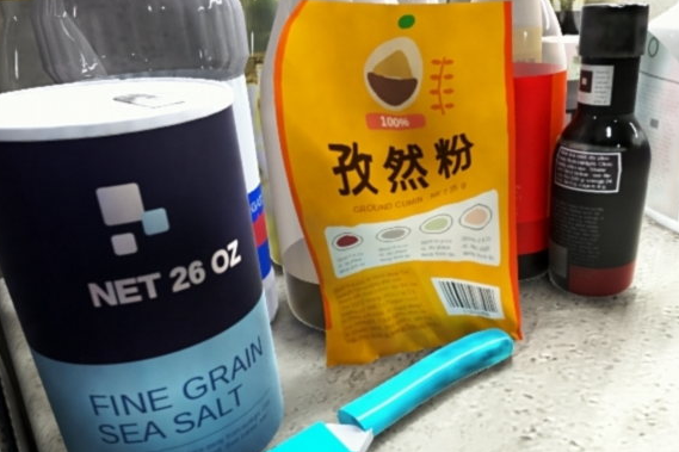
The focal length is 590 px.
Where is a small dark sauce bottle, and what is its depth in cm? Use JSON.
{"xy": [604, 116], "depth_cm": 30.5}
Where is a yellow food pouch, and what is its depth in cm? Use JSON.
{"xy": [380, 206], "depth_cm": 26.3}
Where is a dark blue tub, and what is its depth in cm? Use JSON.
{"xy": [113, 223], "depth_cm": 17.6}
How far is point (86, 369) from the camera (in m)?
0.193
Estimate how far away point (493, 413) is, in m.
0.254
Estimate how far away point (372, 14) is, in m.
0.259
